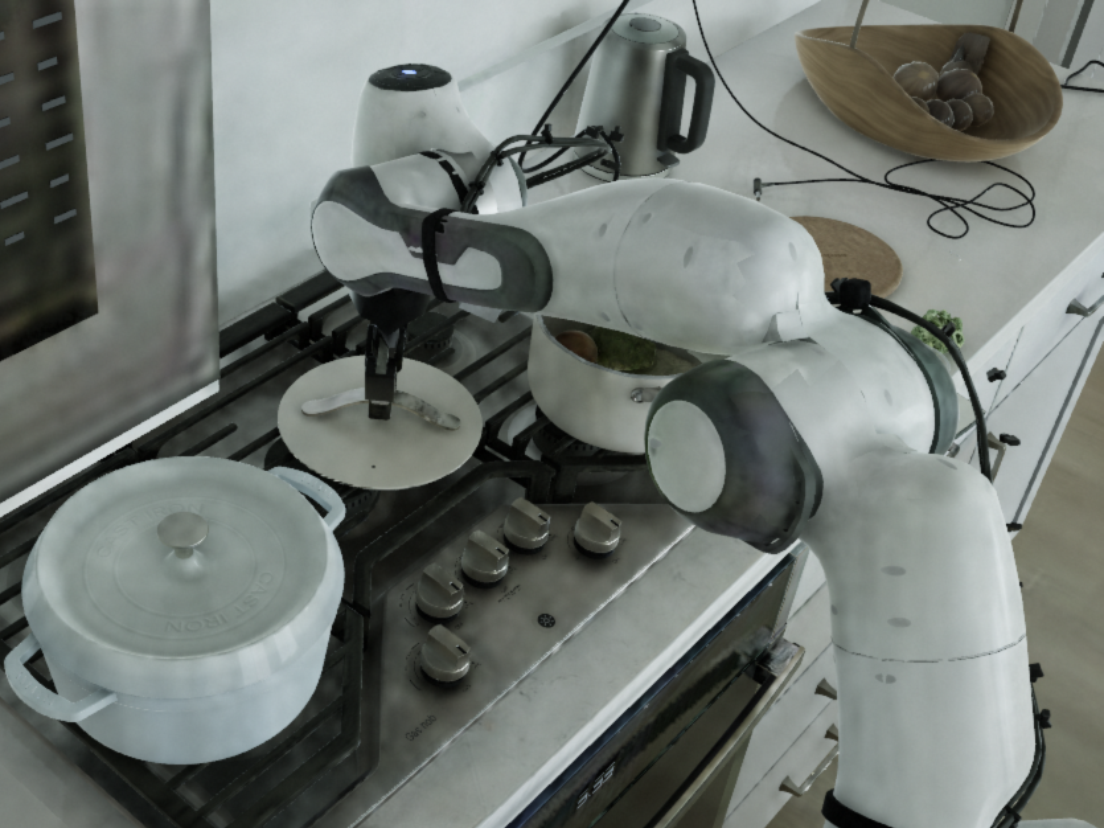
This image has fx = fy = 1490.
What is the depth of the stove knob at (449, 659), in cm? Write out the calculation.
Physical span ≈ 4.3 cm
Opposite edges: (424, 643), (467, 671)
Span in the image = sqrt((467 - 424)^2 + (671 - 643)^2) = 51 px
Depth = focal length * physical span / span in the image = 1490 * 4.3 / 51 = 125.6 cm
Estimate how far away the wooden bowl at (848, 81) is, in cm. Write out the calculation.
Physical span ≈ 34.1 cm
Opposite edges: (807, 80), (1058, 80)
Span in the image = 1058 - 807 = 251 px
Depth = focal length * physical span / span in the image = 1490 * 34.1 / 251 = 202.4 cm
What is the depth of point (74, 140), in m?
0.59
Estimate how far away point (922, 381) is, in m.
0.93
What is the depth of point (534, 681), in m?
1.29
